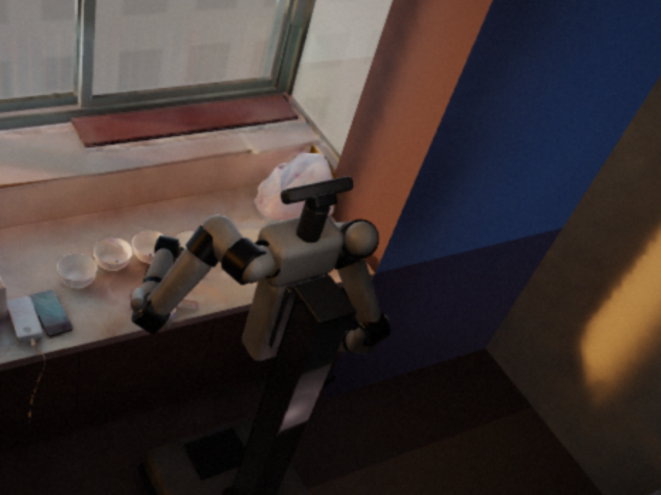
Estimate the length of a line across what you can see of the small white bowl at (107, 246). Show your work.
Actual size ≈ 11.8 cm
Edges: (93, 253), (131, 253)
Apparent size = 131 − 93 = 38 px
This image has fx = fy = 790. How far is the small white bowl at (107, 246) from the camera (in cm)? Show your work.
Distance from the camera = focal length × actual size / apparent size = 790 × 11.8 / 38 = 245.3 cm
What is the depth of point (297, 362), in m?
1.978
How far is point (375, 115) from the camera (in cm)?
250.1
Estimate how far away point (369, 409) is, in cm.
326.2
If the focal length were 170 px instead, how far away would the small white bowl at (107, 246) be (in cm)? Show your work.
Distance from the camera = focal length × actual size / apparent size = 170 × 11.8 / 38 = 52.8 cm
